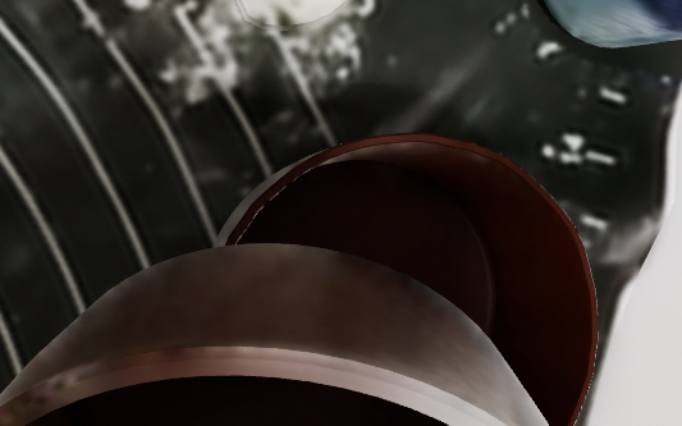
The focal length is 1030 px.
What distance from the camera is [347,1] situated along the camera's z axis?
0.588 ft

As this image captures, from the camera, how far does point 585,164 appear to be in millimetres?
196

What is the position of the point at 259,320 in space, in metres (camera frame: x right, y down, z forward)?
(-0.007, 0.009, 0.085)

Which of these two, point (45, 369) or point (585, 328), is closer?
point (45, 369)

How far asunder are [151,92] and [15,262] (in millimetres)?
37

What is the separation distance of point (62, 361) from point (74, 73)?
0.312ft

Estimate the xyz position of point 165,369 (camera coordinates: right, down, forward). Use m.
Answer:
(-0.014, 0.012, 0.081)

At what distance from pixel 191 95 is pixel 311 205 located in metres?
0.028

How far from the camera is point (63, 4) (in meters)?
0.170

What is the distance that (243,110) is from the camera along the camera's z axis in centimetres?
17.9

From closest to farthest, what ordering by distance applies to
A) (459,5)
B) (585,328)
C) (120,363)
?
(120,363) → (585,328) → (459,5)

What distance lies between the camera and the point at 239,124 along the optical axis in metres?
0.180

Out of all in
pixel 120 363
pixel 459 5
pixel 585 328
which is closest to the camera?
pixel 120 363

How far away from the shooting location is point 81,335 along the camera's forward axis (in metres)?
0.091

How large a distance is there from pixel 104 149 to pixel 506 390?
103 millimetres

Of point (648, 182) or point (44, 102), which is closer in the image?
point (44, 102)

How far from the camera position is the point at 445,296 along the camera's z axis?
0.187 meters

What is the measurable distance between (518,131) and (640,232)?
3.2 centimetres

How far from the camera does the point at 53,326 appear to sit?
0.175 meters

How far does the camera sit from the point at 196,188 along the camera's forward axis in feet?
0.587

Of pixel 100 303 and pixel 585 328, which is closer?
pixel 100 303

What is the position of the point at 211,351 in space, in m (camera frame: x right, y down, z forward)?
(-0.010, 0.011, 0.080)

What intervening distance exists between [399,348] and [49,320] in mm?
105
